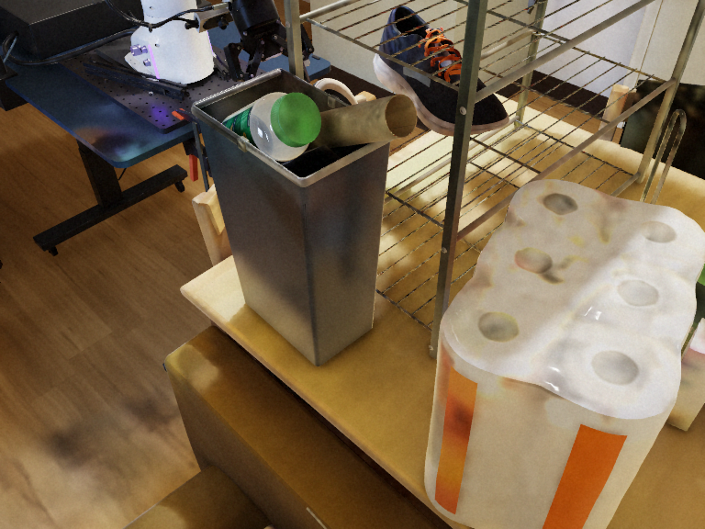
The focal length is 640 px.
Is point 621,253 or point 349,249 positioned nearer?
point 621,253

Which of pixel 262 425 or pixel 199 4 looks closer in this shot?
pixel 262 425

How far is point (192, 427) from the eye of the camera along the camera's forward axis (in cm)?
117.1

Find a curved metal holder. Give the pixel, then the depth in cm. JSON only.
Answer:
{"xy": [681, 130], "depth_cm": 85.6}

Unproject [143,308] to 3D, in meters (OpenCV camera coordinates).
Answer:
(-0.670, 0.140, 2.059)

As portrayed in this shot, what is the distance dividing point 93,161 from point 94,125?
2.941 feet

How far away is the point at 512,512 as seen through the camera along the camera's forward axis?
0.711 metres

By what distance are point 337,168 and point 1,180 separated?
2.328 meters

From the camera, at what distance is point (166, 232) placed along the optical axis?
2.324m

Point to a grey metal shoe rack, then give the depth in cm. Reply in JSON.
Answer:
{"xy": [295, 36], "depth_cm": 82.5}

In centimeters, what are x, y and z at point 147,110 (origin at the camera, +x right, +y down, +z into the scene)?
(-43.1, -32.3, 134.9)

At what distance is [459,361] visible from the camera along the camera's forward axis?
0.589 m

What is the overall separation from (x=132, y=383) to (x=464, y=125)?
57.96 inches

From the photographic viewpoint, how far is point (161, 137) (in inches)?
51.09

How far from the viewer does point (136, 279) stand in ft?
7.063

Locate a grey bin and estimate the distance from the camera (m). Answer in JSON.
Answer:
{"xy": [295, 218], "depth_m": 0.740}

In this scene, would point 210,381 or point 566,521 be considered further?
point 210,381

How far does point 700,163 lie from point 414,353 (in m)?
0.811

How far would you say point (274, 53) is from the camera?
1080 mm

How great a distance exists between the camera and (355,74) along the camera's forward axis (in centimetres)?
293.4
